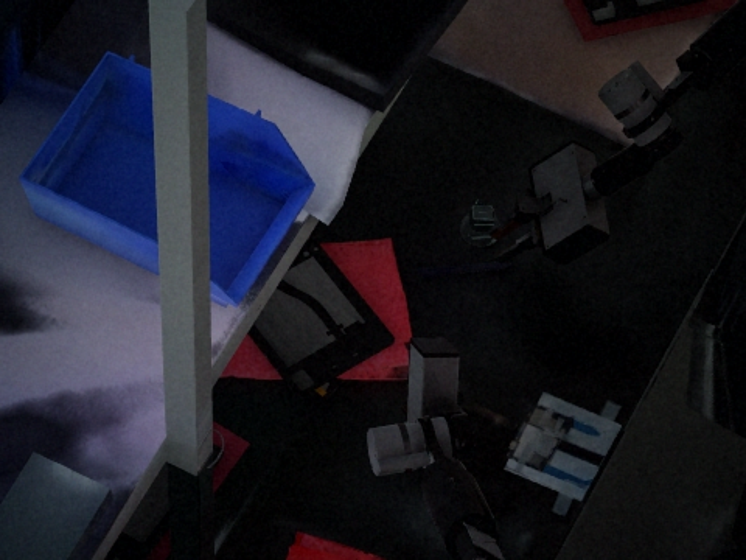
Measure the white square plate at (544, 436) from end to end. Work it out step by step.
Actual span ≈ 12.0 cm
Opposite edges: (518, 427), (601, 463)
Apparent span = √((601 - 518)² + (463 - 427)²) = 90 px
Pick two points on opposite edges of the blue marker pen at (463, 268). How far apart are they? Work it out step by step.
Actual span ≈ 13.3 cm
Opposite edges: (418, 272), (514, 264)
Apparent span = √((514 - 418)² + (272 - 264)²) = 96 px
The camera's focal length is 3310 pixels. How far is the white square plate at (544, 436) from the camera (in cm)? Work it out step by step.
Distance = focal length · actual span / apparent span = 3310 · 12.0 / 90 = 441.3 cm
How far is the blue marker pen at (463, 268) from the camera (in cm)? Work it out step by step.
Distance = focal length · actual span / apparent span = 3310 · 13.3 / 96 = 458.6 cm
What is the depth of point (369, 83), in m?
4.08
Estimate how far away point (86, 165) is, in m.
4.03
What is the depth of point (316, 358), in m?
4.42
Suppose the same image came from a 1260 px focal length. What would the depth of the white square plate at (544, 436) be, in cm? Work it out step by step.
Distance = focal length · actual span / apparent span = 1260 · 12.0 / 90 = 168.0 cm
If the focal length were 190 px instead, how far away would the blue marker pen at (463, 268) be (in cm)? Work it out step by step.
Distance = focal length · actual span / apparent span = 190 · 13.3 / 96 = 26.3 cm
